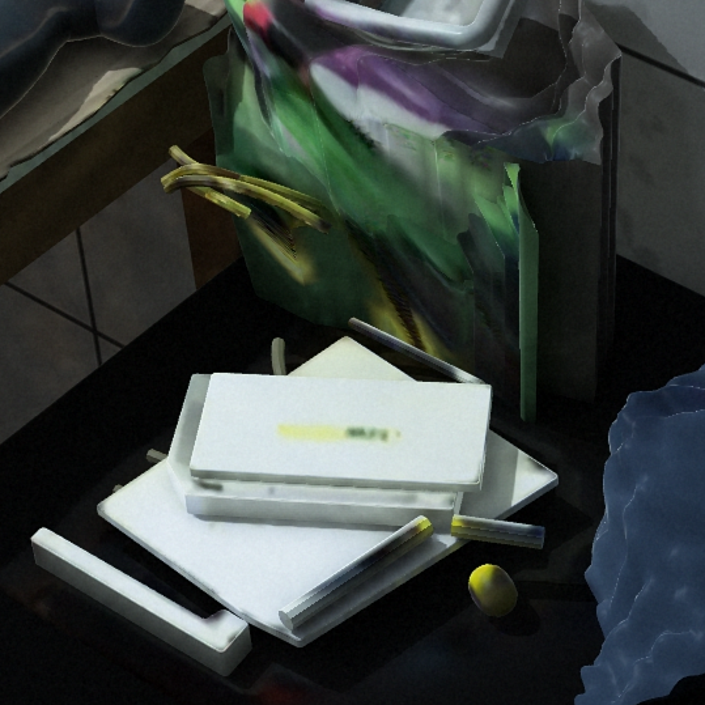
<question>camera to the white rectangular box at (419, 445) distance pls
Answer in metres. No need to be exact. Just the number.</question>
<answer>2.0</answer>
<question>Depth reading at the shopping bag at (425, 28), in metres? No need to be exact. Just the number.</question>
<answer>2.0</answer>
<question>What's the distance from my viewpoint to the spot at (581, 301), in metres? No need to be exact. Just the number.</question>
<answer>2.0</answer>
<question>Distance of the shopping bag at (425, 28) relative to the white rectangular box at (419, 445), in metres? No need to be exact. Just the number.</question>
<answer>0.2</answer>
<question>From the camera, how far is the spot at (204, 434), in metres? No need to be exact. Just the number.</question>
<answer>2.0</answer>
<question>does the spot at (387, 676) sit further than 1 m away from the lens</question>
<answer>yes</answer>
